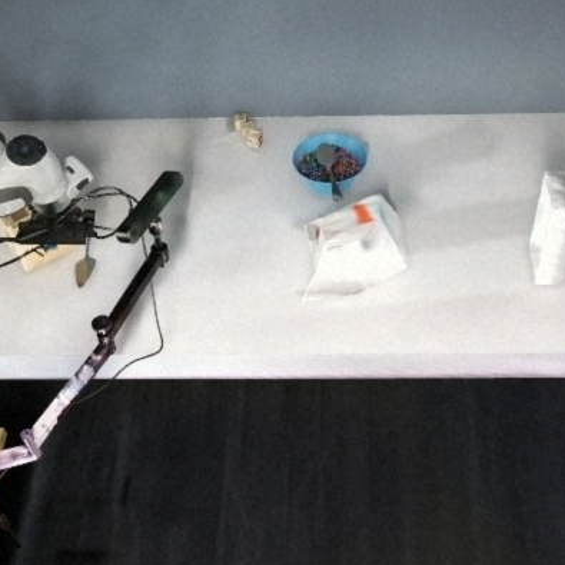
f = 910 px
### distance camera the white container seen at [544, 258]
The depth is 6.2 feet.

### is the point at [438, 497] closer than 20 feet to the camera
yes

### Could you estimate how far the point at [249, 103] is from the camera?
Somewhere near 7.7 feet.

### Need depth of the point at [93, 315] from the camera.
Roughly 6.5 feet.

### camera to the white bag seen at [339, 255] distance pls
It's about 6.4 feet away.

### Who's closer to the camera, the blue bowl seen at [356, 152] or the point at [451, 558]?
The blue bowl seen at [356, 152], by the look of it.

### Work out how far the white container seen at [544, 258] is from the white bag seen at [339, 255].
That's roughly 1.4 feet.

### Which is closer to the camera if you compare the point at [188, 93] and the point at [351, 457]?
Should be the point at [188, 93].

